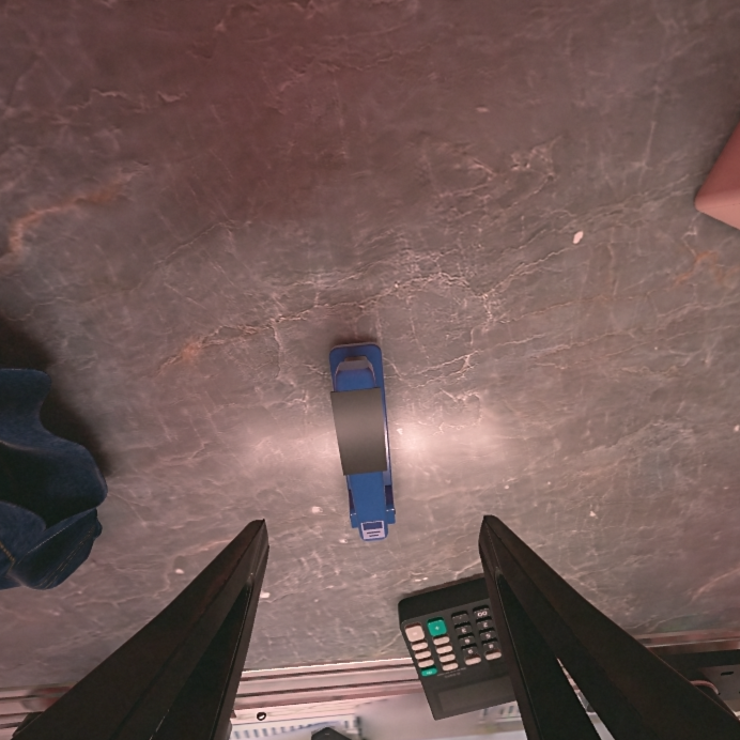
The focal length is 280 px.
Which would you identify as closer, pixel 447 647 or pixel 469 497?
pixel 469 497

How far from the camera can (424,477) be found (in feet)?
0.771

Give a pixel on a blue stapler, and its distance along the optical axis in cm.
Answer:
[363,451], 16.3 cm

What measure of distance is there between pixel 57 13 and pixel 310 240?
15.5 centimetres

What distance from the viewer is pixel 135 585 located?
0.849 feet

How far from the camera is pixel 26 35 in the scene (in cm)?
14.6

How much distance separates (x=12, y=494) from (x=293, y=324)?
23.3 centimetres

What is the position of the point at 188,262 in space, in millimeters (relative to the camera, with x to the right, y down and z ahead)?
(-115, -67, 179)

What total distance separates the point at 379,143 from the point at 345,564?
1.093 feet

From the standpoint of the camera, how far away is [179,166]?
0.164m

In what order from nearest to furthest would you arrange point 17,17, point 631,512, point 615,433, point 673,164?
point 17,17, point 673,164, point 615,433, point 631,512

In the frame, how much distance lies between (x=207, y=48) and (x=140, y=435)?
0.804 ft

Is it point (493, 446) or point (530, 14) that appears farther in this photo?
point (493, 446)

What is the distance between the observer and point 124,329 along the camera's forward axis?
0.624ft

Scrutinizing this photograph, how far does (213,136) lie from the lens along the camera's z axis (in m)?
0.160

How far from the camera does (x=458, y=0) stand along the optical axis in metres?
0.146

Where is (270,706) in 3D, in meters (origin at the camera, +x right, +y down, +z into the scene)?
(-0.116, 0.394, 0.319)

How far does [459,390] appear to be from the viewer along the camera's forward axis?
21.2 cm
